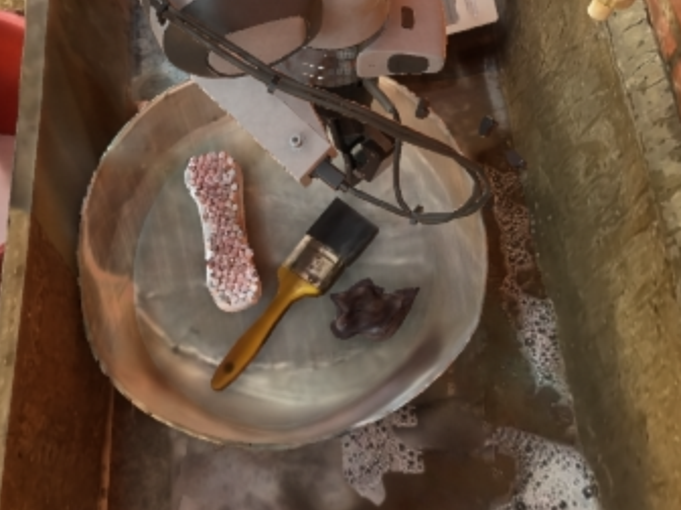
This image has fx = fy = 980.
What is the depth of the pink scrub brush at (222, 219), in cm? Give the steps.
Real span ≈ 16.0 cm
Opposite edges: (208, 154), (242, 309)
Span in the image = √((242 - 208)² + (309 - 154)²) = 159 px
Distance = focal length × real span / span in the image = 980 × 16.0 / 159 = 98.6 cm
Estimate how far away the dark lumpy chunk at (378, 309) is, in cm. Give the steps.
Real span ≈ 7.0 cm
Opposite edges: (334, 307), (408, 311)
Span in the image = √((408 - 334)² + (311 - 307)²) = 74 px
Distance = focal length × real span / span in the image = 980 × 7.0 / 74 = 92.7 cm
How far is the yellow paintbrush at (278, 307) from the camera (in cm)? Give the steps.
Real span ≈ 22.3 cm
Opposite edges: (211, 386), (360, 212)
Span in the image = √((360 - 211)² + (386 - 212)²) = 229 px
Distance = focal length × real span / span in the image = 980 × 22.3 / 229 = 95.4 cm
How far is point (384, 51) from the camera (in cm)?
72.6
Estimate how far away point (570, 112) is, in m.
0.941
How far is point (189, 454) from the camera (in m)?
0.916
